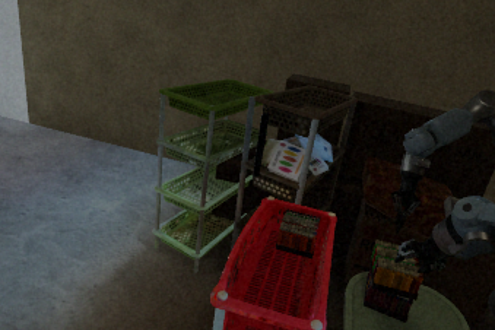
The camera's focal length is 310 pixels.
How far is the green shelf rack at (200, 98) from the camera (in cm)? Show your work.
True size ~ 90.1 cm
Edges: (171, 246), (219, 80)
Size in pixels = sqrt((219 - 171)**2 + (246 - 80)**2) = 173 px
Depth = focal length * true size / size in pixels = 310 * 90.1 / 173 = 161.5 cm
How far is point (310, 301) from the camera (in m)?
0.878
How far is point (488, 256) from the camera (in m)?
1.450
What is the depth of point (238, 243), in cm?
92.4
